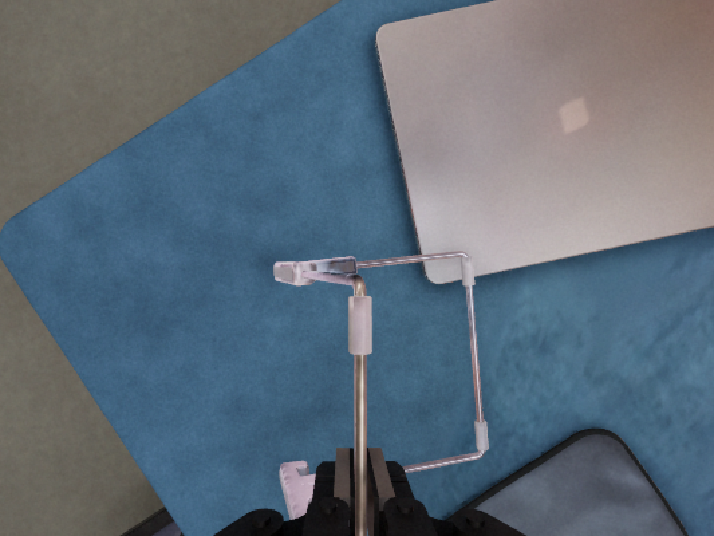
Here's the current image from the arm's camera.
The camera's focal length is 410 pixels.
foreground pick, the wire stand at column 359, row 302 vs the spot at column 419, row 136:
wire stand at column 359, row 302
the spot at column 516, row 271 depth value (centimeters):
36
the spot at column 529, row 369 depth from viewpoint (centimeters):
36
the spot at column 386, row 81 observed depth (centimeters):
33
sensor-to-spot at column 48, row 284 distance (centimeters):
33
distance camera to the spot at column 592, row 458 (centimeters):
35
